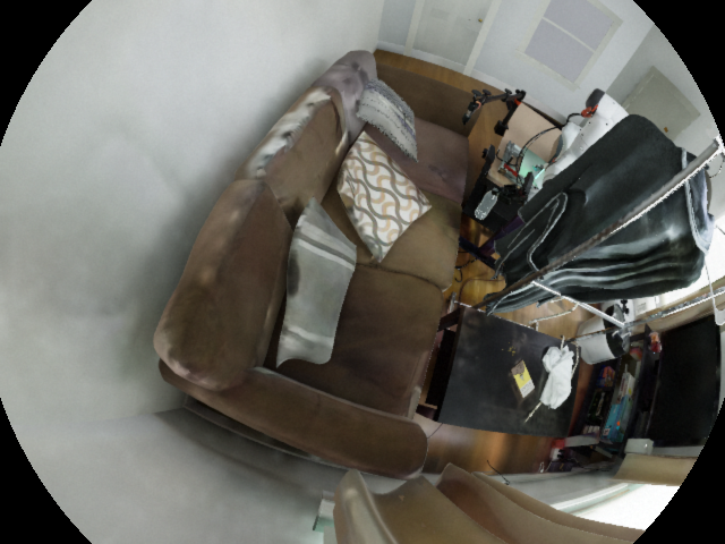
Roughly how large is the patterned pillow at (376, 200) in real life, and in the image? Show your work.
Actual size ≈ 42.1 cm
Edge pixels: (341, 165), (405, 229)
Size in the image = √((405 - 341)² + (229 - 165)²) = 91 px
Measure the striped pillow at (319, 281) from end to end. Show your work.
Actual size ≈ 58.0 cm
Edge pixels: (310, 361), (327, 214)
Size in the image = √((327 - 310)² + (361 - 214)²) = 148 px
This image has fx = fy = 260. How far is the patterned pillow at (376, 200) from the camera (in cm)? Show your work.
Depth = focal length · actual size / size in the image = 260 · 42.1 / 91 = 120.3 cm
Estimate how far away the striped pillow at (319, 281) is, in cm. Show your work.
Depth = focal length · actual size / size in the image = 260 · 58.0 / 148 = 101.9 cm
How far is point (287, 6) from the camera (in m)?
0.821
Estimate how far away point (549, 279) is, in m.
0.791
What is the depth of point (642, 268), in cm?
41.4
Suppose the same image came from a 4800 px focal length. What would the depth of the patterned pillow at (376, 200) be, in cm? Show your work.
Depth = focal length · actual size / size in the image = 4800 · 42.1 / 91 = 2220.7 cm
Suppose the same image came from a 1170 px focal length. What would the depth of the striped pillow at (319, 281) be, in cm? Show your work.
Depth = focal length · actual size / size in the image = 1170 · 58.0 / 148 = 458.5 cm
